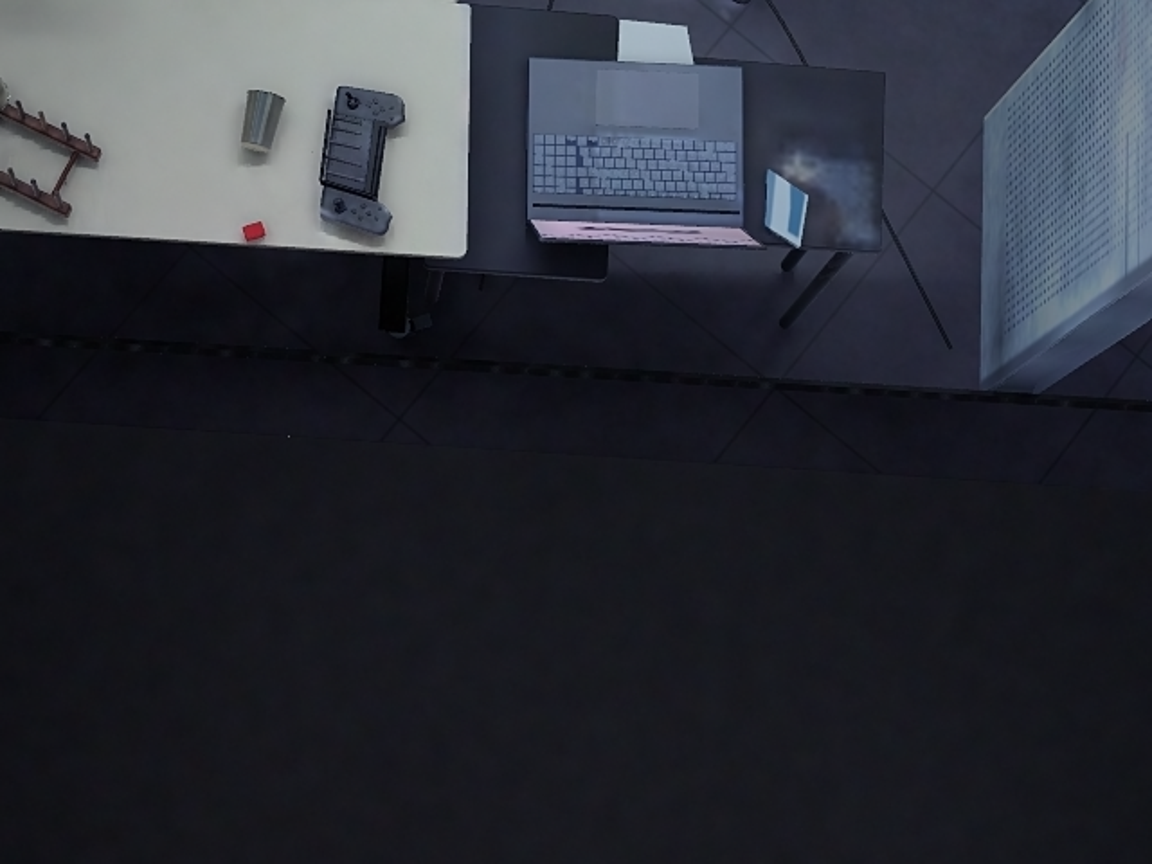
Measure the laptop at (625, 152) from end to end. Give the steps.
True size ≈ 35.4 cm
Opposite edges: (527, 149), (742, 157)
Size in the image = sqrt((742 - 527)^2 + (157 - 149)^2) = 215 px
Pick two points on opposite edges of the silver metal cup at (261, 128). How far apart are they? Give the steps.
True size ≈ 9.0 cm
Opposite edges: (259, 150), (267, 92)
Size in the image = sqrt((267 - 259)^2 + (150 - 92)^2) = 59 px
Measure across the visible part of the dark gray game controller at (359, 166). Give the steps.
True size ≈ 22.4 cm
Opposite edges: (351, 230), (369, 90)
Size in the image = sqrt((369 - 351)^2 + (230 - 90)^2) = 141 px
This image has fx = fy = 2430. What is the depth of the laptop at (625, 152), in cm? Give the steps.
Distance from the camera = focal length * true size / size in the image = 2430 * 35.4 / 215 = 400.1 cm
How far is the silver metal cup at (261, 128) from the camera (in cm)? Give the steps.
Distance from the camera = focal length * true size / size in the image = 2430 * 9.0 / 59 = 370.7 cm
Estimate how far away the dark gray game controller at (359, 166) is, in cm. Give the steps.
Distance from the camera = focal length * true size / size in the image = 2430 * 22.4 / 141 = 386.0 cm
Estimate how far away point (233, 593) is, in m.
4.384
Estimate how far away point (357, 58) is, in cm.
378.6
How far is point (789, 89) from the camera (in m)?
4.023
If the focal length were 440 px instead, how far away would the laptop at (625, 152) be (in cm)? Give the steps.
Distance from the camera = focal length * true size / size in the image = 440 * 35.4 / 215 = 72.4 cm
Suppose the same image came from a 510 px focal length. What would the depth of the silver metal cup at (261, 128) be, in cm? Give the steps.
Distance from the camera = focal length * true size / size in the image = 510 * 9.0 / 59 = 77.8 cm
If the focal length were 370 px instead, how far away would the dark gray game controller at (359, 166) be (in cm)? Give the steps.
Distance from the camera = focal length * true size / size in the image = 370 * 22.4 / 141 = 58.8 cm
